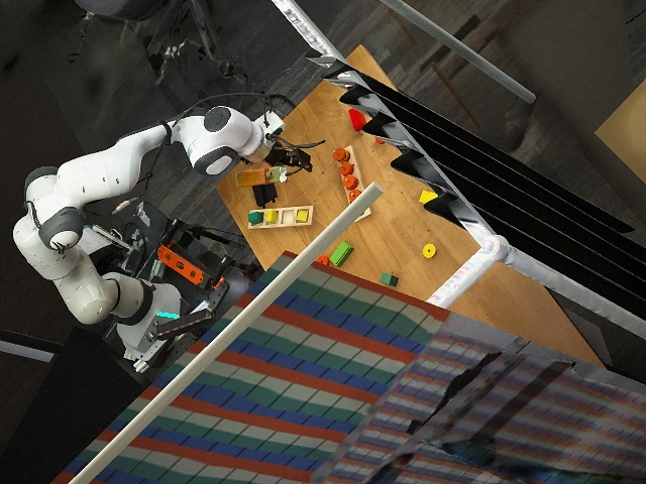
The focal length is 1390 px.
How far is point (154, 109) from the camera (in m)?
5.418
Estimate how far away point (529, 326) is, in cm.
330.0
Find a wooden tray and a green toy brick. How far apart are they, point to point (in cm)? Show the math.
Wooden tray: at (290, 214), depth: about 378.3 cm
Green toy brick: at (337, 260), depth: about 363.1 cm
Gap in the image plane: about 17.8 cm
Depth gap = 378.3 - 363.1 = 15.2 cm
Total distance = sqrt(gap in the image plane^2 + depth gap^2) = sqrt(17.8^2 + 15.2^2) = 23.4 cm
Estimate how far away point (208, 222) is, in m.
5.118
